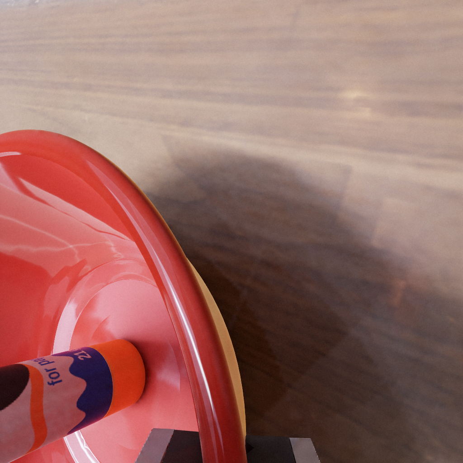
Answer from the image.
**Question:** in gripper frame, up/down to the orange glue stick @ [92, 376]?
**Answer:** Up 0.009 metres.

**Question:** In this picture, the orange glue stick @ [92, 376] is left of the gripper or right?
(a) left (b) right
**Answer:** a

**Question:** Distance the end effector must still advance to draw even with the orange glue stick @ [92, 376]?
(a) 0.056 metres (b) 0.009 metres (c) 0.017 metres (d) 0.031 metres
**Answer:** d

